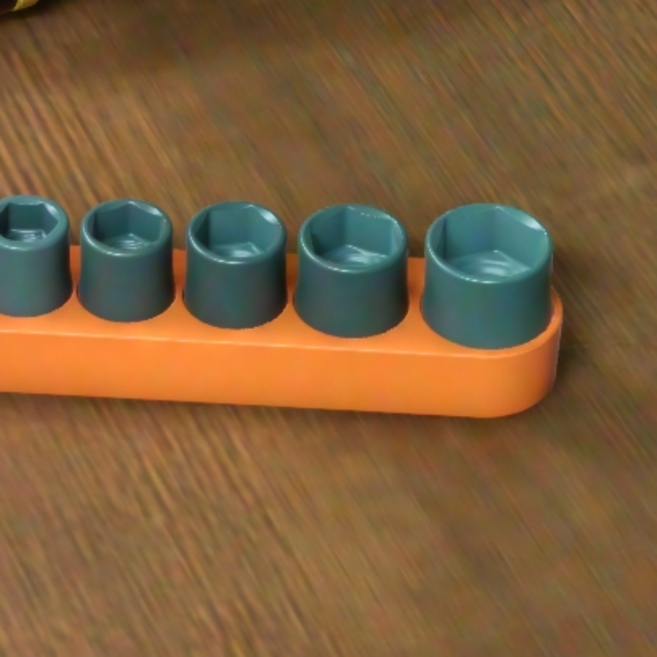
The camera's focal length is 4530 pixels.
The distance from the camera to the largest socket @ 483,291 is 54.3 centimeters.
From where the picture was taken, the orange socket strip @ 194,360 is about 55.0 centimeters away.
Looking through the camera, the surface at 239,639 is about 52.4 centimeters away.
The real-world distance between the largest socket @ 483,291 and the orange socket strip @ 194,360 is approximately 3.7 centimeters.
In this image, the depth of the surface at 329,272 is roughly 54.4 centimeters.
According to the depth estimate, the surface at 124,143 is 59.5 centimeters from the camera.
